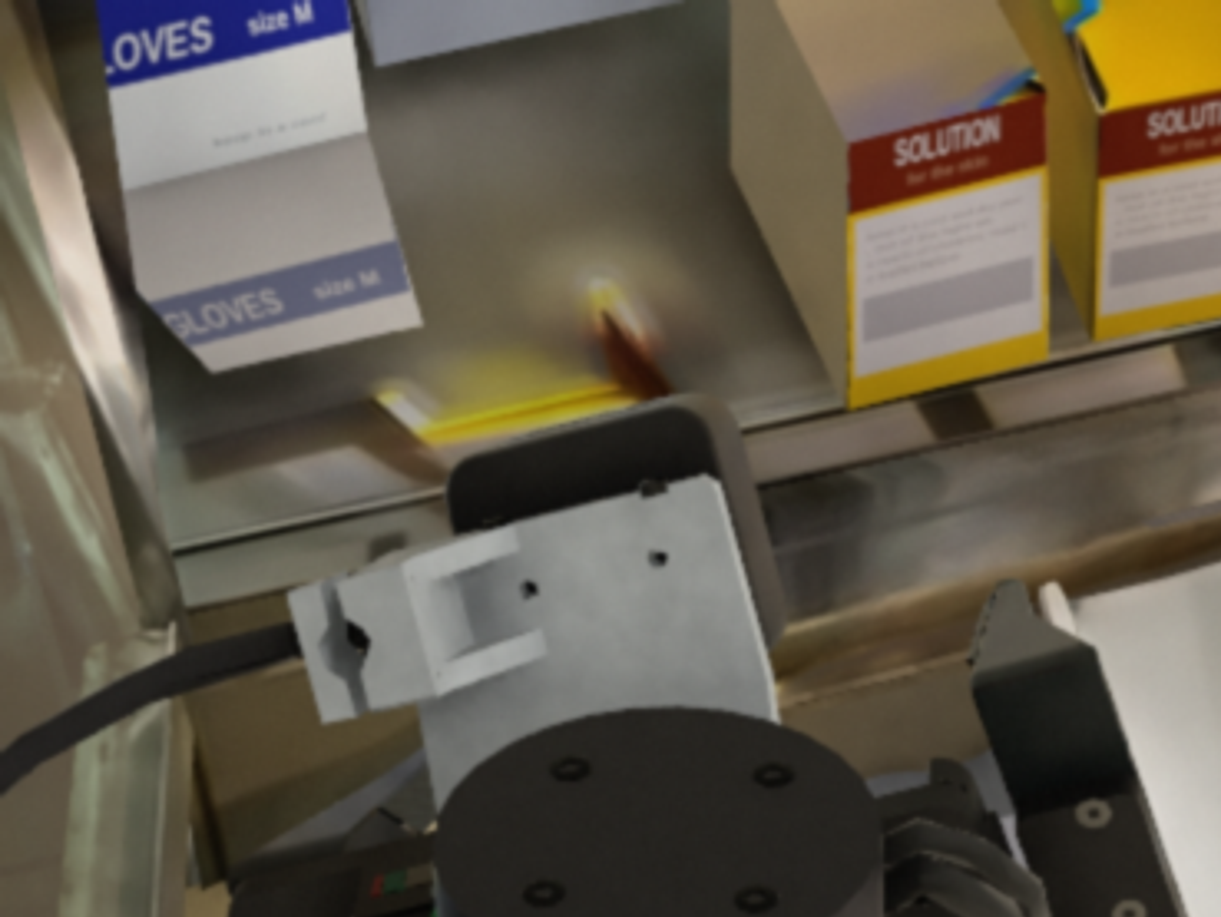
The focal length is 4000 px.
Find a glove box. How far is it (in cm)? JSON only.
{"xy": [329, 266], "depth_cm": 107.0}
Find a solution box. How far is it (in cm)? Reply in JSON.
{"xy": [918, 240], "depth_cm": 101.4}
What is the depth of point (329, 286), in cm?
107.0
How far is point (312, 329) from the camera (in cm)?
106.9
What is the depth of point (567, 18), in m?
1.150
